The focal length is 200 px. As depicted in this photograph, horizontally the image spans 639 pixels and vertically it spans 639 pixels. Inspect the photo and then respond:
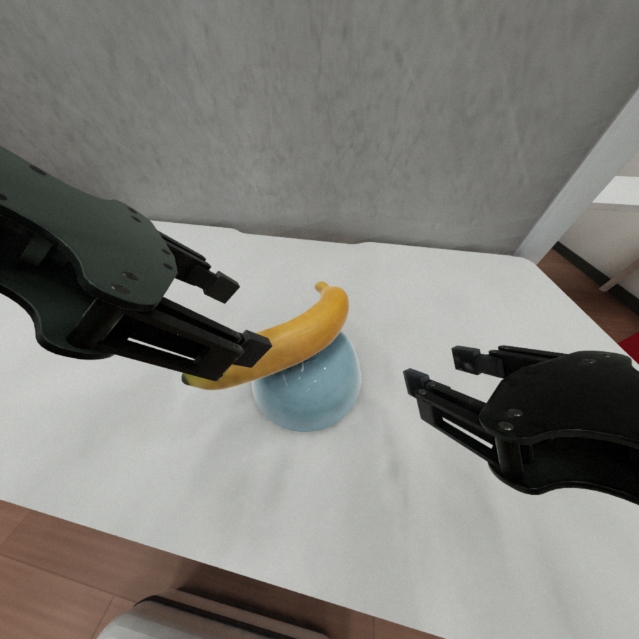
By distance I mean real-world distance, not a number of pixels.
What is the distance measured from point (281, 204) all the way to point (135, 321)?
555mm

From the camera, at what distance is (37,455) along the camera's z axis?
207 mm

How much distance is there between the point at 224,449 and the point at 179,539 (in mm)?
67

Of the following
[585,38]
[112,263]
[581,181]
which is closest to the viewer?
[112,263]

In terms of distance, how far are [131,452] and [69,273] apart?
9.12 inches

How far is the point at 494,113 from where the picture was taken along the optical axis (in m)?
0.356

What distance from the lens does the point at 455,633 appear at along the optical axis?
0.460 ft

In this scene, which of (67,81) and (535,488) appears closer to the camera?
(535,488)

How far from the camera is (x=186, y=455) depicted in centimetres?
20.9

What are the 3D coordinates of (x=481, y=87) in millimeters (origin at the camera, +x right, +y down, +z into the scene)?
(276, -396, 338)

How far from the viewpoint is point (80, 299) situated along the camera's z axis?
0.234 ft

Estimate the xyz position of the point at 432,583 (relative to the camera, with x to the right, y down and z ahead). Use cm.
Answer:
(8.8, 20.6, 15.5)

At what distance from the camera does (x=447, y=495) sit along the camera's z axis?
0.625ft

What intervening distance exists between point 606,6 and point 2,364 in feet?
3.172

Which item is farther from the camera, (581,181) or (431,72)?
(581,181)

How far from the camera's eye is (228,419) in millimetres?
234

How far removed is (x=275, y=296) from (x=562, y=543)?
1.429 feet

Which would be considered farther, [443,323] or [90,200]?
[443,323]

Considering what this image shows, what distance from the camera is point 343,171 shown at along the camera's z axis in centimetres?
45.7

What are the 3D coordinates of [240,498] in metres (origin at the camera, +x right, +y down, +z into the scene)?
(-0.074, 0.169, 0.187)

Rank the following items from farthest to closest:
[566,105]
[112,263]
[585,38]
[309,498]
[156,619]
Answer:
[156,619]
[566,105]
[585,38]
[309,498]
[112,263]

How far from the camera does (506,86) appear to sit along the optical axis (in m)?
0.332

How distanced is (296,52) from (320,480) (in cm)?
65.0
